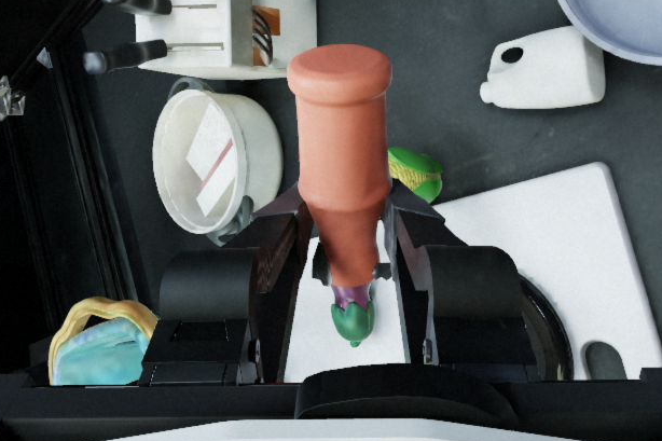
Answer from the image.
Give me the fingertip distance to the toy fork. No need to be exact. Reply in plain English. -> Something like 21 centimeters.
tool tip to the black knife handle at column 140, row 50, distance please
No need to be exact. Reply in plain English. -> 21 centimeters.
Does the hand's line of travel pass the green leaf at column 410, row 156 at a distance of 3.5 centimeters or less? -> No
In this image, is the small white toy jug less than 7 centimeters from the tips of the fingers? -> No
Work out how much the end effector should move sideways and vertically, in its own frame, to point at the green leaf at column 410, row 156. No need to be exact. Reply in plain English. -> Move the gripper 3 centimeters right and 7 centimeters down.
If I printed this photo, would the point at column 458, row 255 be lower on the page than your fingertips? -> Yes.
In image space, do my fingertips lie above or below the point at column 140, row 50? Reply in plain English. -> In the picture, the fingertips are below the point at column 140, row 50.
